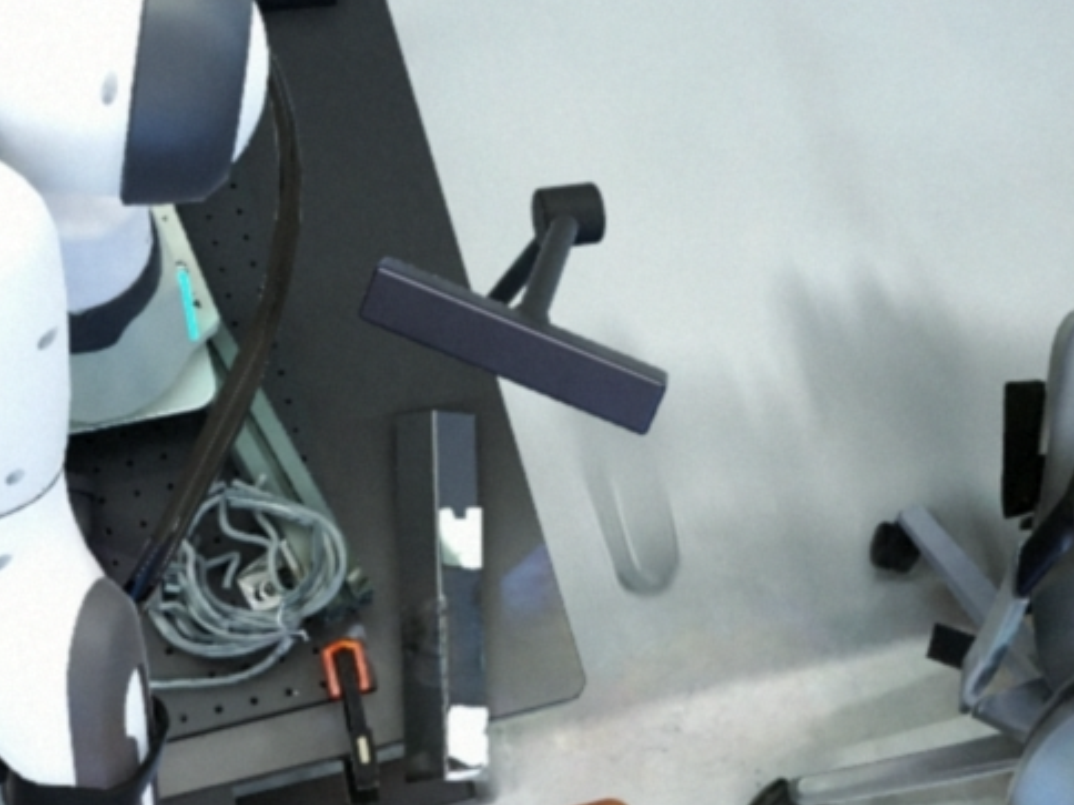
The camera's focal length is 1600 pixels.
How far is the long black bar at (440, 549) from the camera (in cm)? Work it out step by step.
Physical size ≈ 28.9 cm
Edge pixels: (437, 410), (447, 780)
Size in pixels = √((447 − 437)² + (780 − 410)²) = 370 px
Depth = focal length × physical size ÷ size in pixels = 1600 × 28.9 ÷ 370 = 125.0 cm
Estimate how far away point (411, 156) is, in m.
1.382
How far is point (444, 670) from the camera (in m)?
1.179
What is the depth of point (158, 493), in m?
1.206
